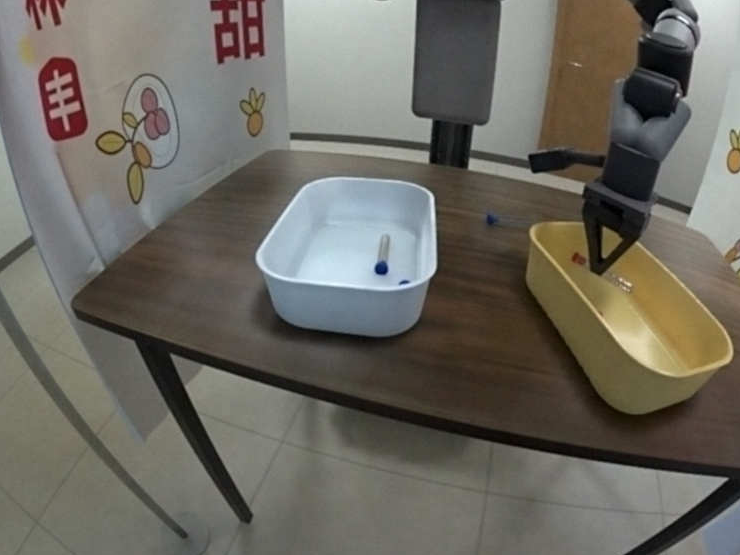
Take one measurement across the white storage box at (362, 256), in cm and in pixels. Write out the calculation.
Physical size: about 16.3 cm
Opposite edges: (260, 248), (436, 262)
Size in pixels = sqrt((436 - 260)^2 + (262 - 248)^2) = 177 px
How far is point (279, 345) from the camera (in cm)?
34.7
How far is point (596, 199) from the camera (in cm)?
30.4
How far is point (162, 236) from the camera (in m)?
0.51
